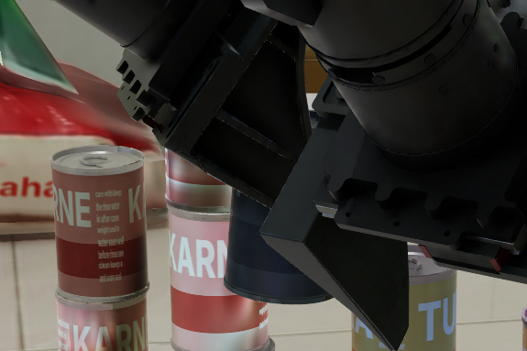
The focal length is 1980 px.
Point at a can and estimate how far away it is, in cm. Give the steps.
Position in the image: (101, 259)
Edges: (96, 144), (102, 302)
Size in pixels = sqrt((102 - 96)**2 + (302 - 144)**2) = 158 px
Physical size ~ 9.6 cm
Distance from the camera = focal length * physical size / size in pixels = 1980 * 9.6 / 158 = 120.3 cm
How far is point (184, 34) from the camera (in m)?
0.831
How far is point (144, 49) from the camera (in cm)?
84.9
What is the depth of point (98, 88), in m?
1.664
